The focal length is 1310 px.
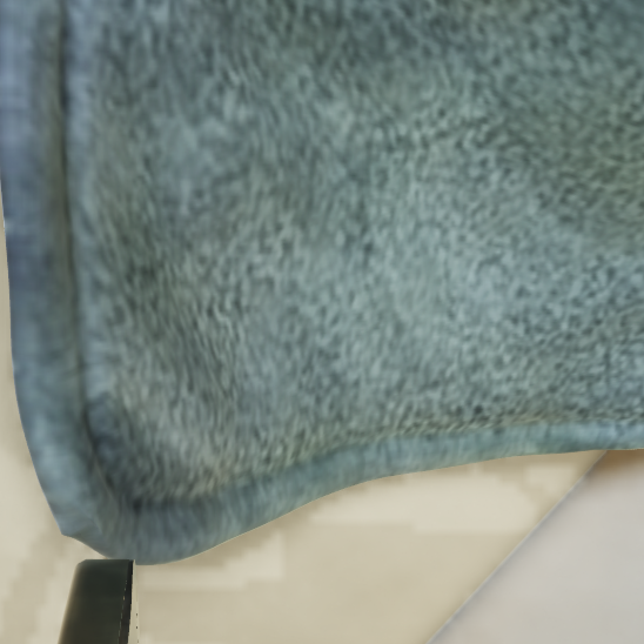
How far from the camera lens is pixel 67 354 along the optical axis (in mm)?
181

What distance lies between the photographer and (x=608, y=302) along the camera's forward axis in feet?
0.914

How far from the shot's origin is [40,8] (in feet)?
0.548

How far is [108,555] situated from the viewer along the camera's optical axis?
0.202m

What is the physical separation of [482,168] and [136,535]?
9.3 centimetres

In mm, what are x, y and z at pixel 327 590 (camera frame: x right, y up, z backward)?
(1, -60, -290)

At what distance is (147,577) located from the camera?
24.5cm

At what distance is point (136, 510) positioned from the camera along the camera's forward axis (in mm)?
206

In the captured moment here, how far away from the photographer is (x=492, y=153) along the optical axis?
24.0cm

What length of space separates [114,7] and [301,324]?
77 mm

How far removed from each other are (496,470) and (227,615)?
0.085m

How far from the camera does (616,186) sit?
250 millimetres

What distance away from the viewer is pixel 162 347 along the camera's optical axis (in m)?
0.201

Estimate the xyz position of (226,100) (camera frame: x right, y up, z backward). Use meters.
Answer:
(-0.015, 0.033, -0.199)

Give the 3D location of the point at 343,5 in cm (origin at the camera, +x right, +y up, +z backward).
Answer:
(0.3, 4.9, -20.5)

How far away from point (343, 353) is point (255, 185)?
0.158ft

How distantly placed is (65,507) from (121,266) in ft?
0.118

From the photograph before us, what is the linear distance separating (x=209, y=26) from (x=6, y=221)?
0.044 meters
